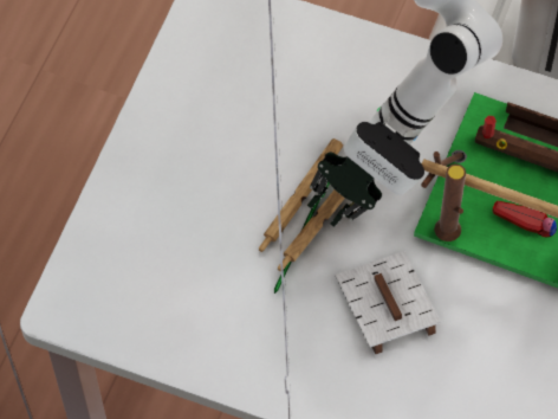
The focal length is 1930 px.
If I'm looking through this camera, how far away is the rafter seen at (294, 246)? (Unit: m) Roughly is fine. Reply in plain English. Around 2.5m.
What depth does the camera see the ridge pole seen at (547, 210) at? (Unit: m) Roughly is fine. Reply in plain English. That's 2.4m.
Is the square panel seen at (382, 284) set back farther from the camera than the spot at (41, 394)? No.
